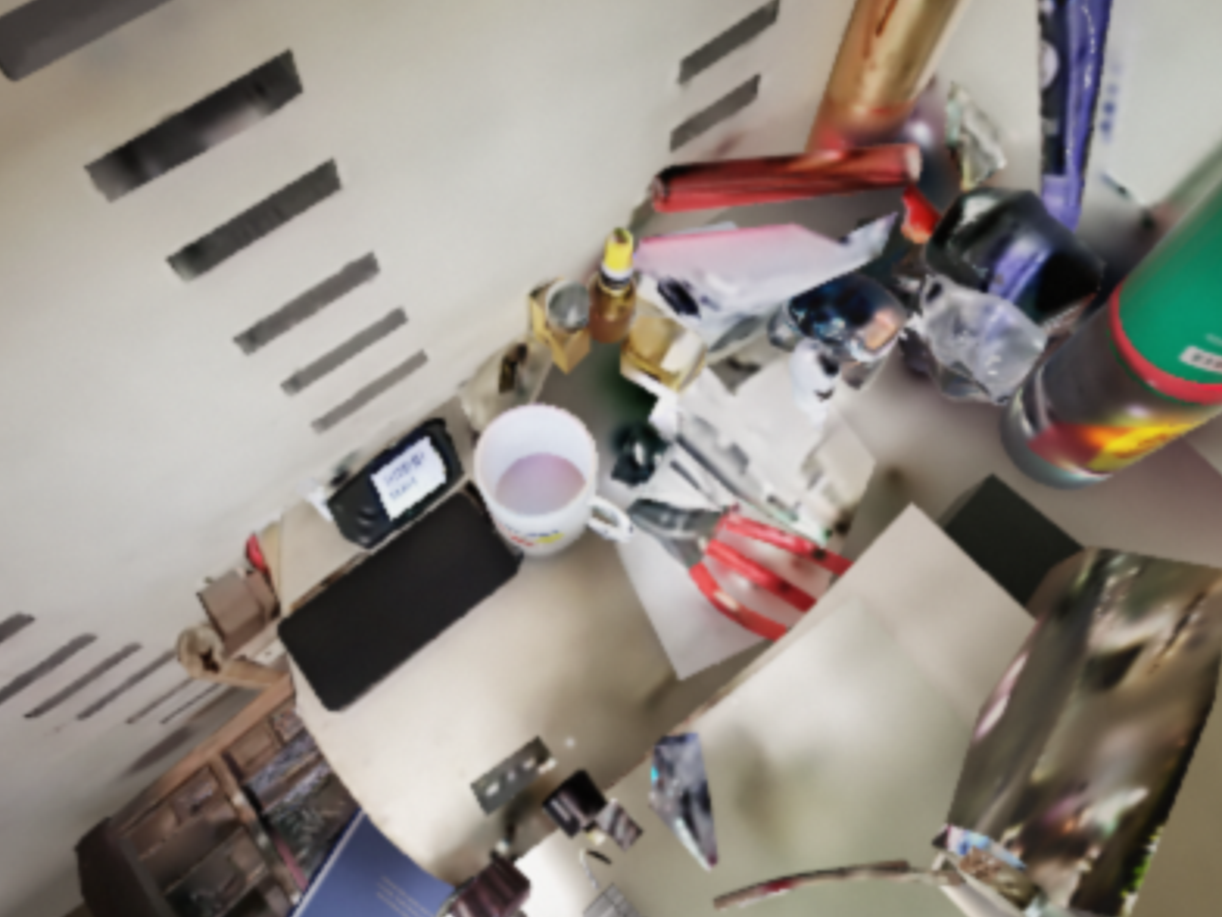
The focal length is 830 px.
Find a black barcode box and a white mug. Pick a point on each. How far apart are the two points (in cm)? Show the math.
Black barcode box: pixel (422, 469), depth ≈ 61.3 cm
White mug: pixel (547, 472), depth ≈ 63.7 cm
Difference in the image plane ≈ 9.2 cm
Depth difference = 63.7 - 61.3 = 2.4 cm
Total distance = sqrt(difference in the image plane^2 + depth difference^2) = sqrt(9.2^2 + 2.4^2) = 9.5 cm
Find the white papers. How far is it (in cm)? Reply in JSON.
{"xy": [818, 463], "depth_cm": 64.1}
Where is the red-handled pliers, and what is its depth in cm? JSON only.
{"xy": [659, 519], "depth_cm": 62.4}
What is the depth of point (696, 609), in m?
0.607
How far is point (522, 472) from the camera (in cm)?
63.7
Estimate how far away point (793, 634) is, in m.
0.500
